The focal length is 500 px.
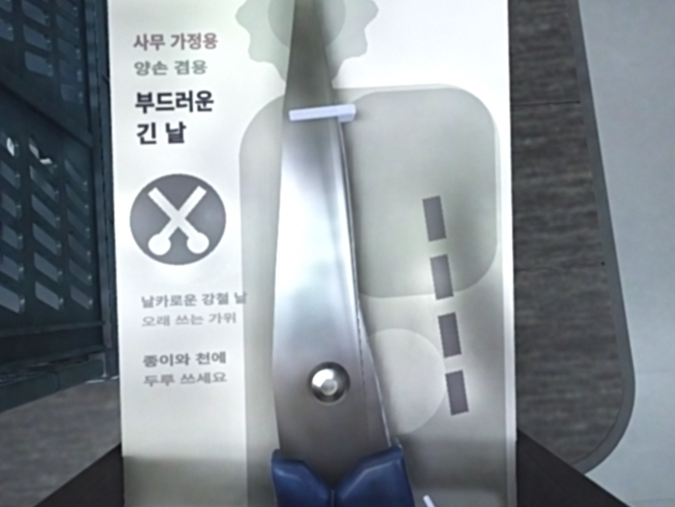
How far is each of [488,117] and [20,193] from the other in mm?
143

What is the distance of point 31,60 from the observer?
0.753 feet

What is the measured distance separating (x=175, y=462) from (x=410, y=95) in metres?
0.081

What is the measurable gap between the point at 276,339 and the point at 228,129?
39mm

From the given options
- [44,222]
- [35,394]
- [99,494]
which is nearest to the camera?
[99,494]

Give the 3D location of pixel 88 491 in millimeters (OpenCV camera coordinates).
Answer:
(-40, 38, 80)

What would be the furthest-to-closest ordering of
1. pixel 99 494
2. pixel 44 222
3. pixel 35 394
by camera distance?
pixel 44 222
pixel 35 394
pixel 99 494

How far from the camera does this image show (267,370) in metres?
0.094

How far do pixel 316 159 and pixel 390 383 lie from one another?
44 mm

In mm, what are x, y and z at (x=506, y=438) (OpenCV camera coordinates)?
(32, 35, 96)

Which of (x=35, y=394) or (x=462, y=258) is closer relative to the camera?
(x=462, y=258)

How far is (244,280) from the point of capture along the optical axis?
3.66 inches

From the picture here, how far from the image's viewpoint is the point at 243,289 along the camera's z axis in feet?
0.305

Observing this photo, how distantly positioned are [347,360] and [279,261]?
2.1cm

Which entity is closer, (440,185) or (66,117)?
(440,185)

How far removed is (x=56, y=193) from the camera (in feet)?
0.602

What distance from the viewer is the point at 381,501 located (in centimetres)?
8.8

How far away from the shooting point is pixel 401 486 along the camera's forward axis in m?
0.088

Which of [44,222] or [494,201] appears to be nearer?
[494,201]

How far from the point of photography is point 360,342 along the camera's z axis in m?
0.089

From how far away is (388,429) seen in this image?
95mm

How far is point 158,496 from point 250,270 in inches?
1.79

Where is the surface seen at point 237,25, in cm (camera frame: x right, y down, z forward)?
(-1.8, -4.1, 9.2)
